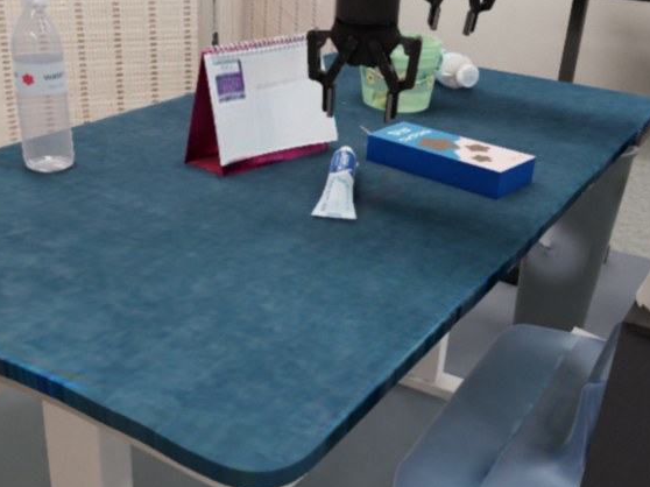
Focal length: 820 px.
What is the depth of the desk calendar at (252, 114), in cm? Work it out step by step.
True size: about 17.0 cm
Opposite edges: (233, 43), (266, 165)
Apparent size = sqrt((266 - 233)^2 + (165 - 43)^2) = 126 px
Distance from the camera = focal length * true size / apparent size = 820 * 17.0 / 126 = 110.6 cm
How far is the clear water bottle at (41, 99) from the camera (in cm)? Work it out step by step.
True size: about 19.9 cm
Opposite edges: (32, 9), (50, 172)
Apparent size = sqrt((50 - 32)^2 + (172 - 9)^2) = 164 px
Distance from the camera = focal length * true size / apparent size = 820 * 19.9 / 164 = 99.5 cm
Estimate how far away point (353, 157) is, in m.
1.098
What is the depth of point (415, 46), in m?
0.957
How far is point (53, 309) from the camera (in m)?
0.749
